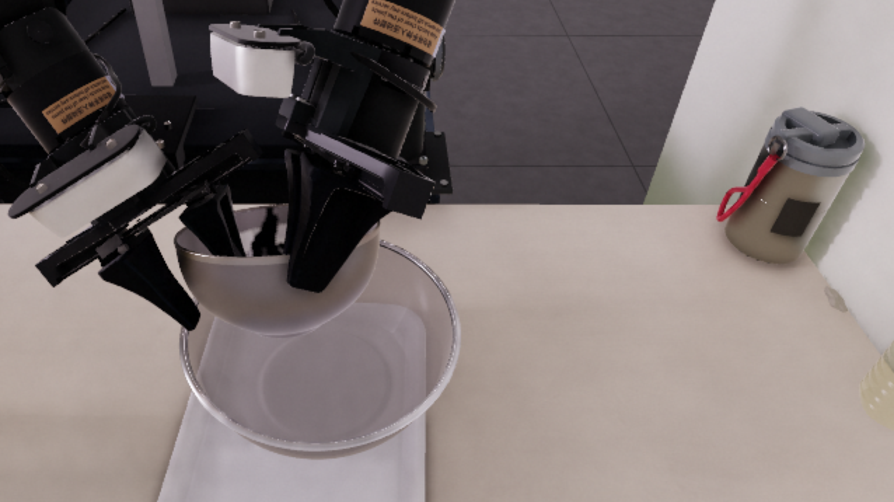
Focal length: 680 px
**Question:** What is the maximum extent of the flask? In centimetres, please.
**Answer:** ~15.7 centimeters.

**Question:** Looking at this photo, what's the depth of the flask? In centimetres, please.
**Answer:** ~62.2 centimeters.

